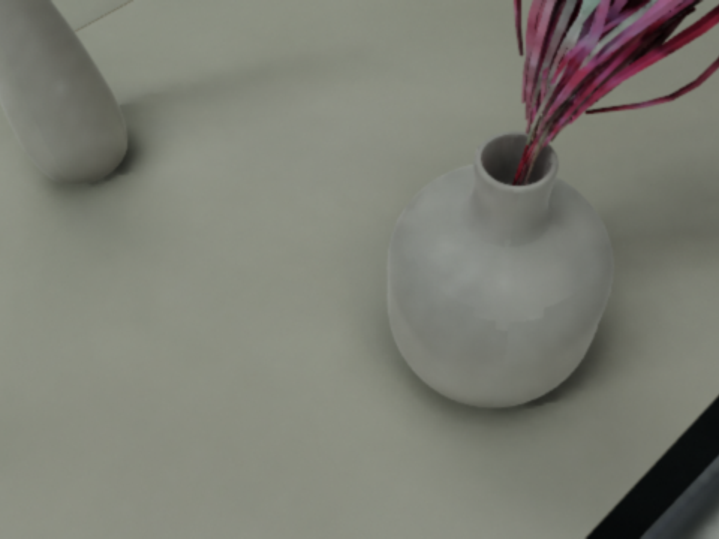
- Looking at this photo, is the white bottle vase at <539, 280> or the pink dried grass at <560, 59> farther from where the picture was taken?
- The white bottle vase.
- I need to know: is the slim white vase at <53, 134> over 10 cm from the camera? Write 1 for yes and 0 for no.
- 1
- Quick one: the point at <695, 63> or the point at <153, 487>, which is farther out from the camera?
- The point at <695, 63>.
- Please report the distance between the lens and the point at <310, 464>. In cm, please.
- About 26.4 cm.
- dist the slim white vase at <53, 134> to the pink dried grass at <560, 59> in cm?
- About 22.6 cm.
